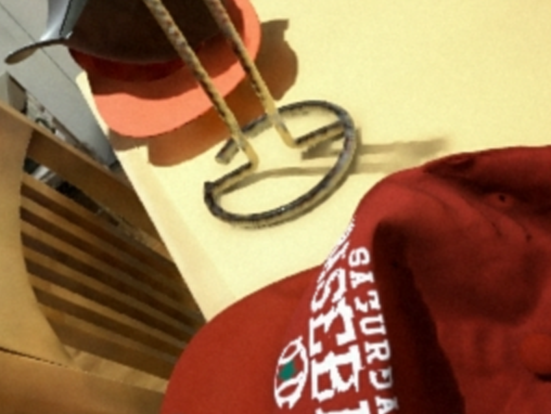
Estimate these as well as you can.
Prompt: What depth does the camera see the metal stand at 229,30 at? Answer in inches. Leave out the unit.
Response: 11.3

Prompt: I need the actual distance from the surface at 290,60 to the metal stand at 229,30, not the on-screen one. Answer in inches. Leave out the unit.
Response: 7.6

Prompt: Can you tell me which is farther away, the surface at 227,192 or the surface at 290,60?
Response: surface at 290,60

Prompt: the surface at 540,322 vs the surface at 399,86, which is further away
Response: surface at 399,86

Prompt: I want the one farther from the camera, the surface at 295,19 or the surface at 153,342.
Response: surface at 295,19

Prompt: Any idea how far the surface at 540,322 is from the surface at 153,342? Answer in inches. Leave out the unit.
Response: 13.5

Prompt: How far into the scene is the surface at 188,210, counting from the camera? Answer in inches. Leave out the unit.
Response: 15.0

